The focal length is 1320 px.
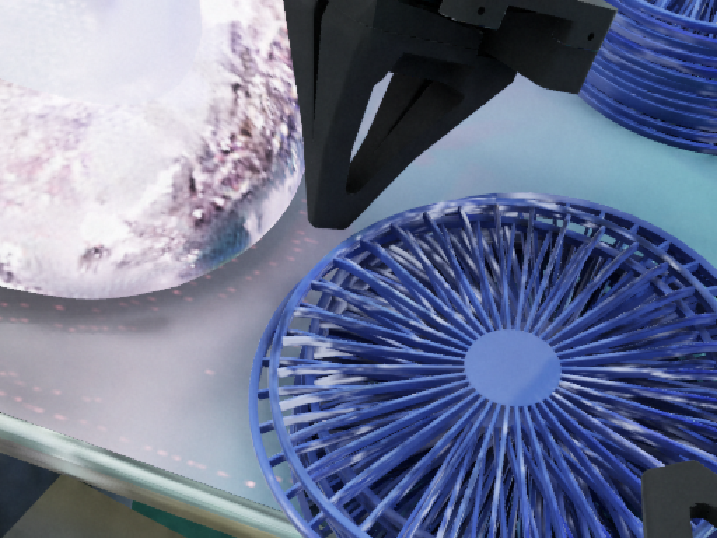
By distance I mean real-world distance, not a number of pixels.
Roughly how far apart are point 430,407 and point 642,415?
6.3cm

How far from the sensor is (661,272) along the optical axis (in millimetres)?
427

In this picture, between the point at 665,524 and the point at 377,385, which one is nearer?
the point at 665,524

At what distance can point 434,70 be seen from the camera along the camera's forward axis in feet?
1.334

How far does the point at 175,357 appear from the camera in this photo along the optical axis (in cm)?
45.1

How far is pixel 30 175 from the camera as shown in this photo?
436mm

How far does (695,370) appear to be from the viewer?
1.299 ft

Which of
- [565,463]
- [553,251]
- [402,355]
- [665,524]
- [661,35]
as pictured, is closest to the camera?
[665,524]

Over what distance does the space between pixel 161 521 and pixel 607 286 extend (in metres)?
0.828

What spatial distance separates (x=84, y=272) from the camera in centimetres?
44.3

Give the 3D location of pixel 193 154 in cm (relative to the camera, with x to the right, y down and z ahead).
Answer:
(-5.6, -3.9, 44.6)

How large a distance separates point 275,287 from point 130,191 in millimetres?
66

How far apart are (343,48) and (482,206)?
0.295 feet

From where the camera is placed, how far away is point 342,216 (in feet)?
1.413

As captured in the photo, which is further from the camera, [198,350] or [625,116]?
[625,116]

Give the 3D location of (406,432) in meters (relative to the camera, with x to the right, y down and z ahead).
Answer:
(0.014, 0.047, 0.384)

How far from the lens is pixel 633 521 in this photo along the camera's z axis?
362 millimetres
